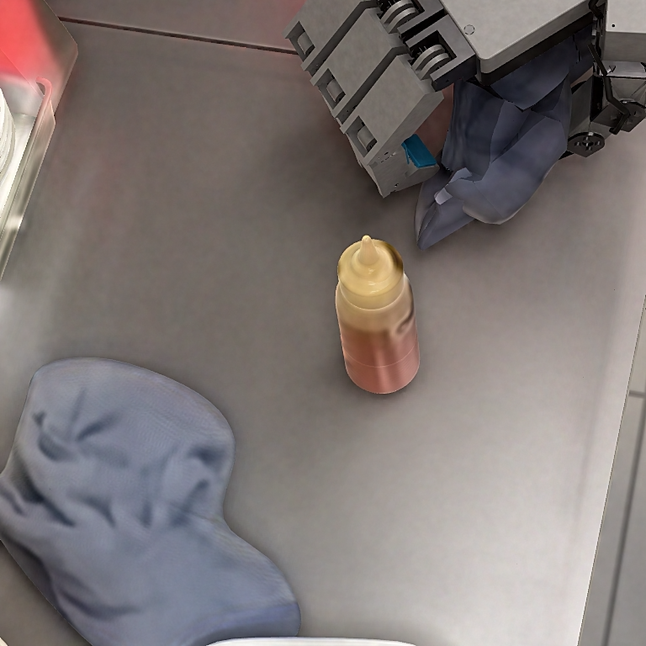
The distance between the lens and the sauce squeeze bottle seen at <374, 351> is 1.002 m.
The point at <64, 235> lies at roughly 1.121 m from the camera.
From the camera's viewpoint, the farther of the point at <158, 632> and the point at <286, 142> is the point at <286, 142>.
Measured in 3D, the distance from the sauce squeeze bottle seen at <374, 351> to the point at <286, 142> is 0.192 m.
